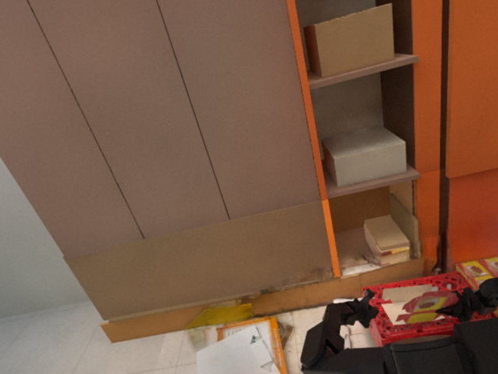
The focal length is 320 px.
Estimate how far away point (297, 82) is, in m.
1.229
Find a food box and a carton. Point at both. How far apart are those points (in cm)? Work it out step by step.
Food box: pixel (463, 268), depth: about 160.7 cm
Carton: pixel (349, 154), depth: about 141.9 cm
Difference across the image: about 82.2 cm
Depth difference = 160.7 - 141.9 = 18.8 cm
Distance = sqrt(difference across the image^2 + depth difference^2) = sqrt(82.2^2 + 18.8^2) = 84.3 cm
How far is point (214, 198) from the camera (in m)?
1.458
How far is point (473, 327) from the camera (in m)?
0.635
